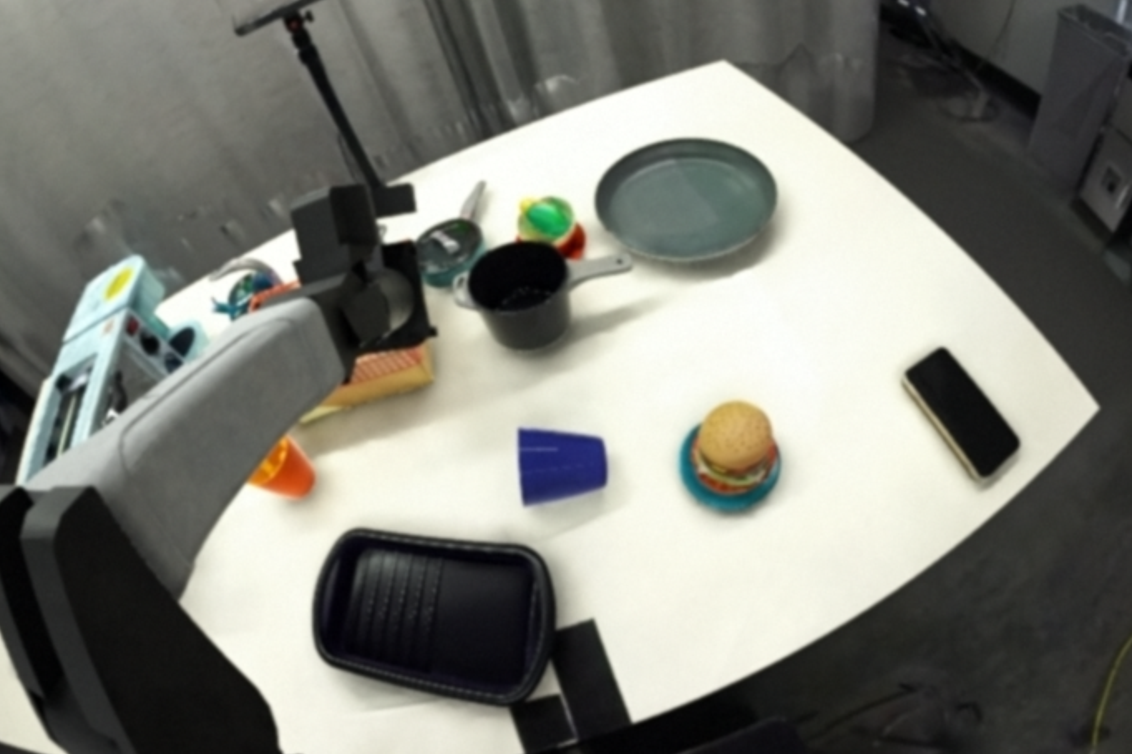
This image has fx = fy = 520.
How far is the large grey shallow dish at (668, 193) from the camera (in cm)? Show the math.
Actual size ≈ 25.0 cm
Edge pixels: (594, 200), (776, 200)
Size in the image = 776 − 594 = 182 px
Distance from the camera = focal length × actual size ÷ size in the image = 520 × 25.0 ÷ 182 = 71.4 cm
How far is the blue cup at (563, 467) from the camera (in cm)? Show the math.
Actual size ≈ 8.1 cm
Edge pixels: (518, 467), (607, 467)
Size in the image = 607 − 518 = 89 px
Distance from the camera = focal length × actual size ÷ size in the image = 520 × 8.1 ÷ 89 = 47.3 cm
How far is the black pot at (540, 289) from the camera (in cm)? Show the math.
Actual size ≈ 11.3 cm
Edge pixels: (507, 242), (572, 311)
Size in the image = √((572 − 507)² + (311 − 242)²) = 95 px
Distance from the camera = focal length × actual size ÷ size in the image = 520 × 11.3 ÷ 95 = 61.9 cm
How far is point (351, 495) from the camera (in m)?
0.537
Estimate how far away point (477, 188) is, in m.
0.810
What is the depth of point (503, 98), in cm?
133.4
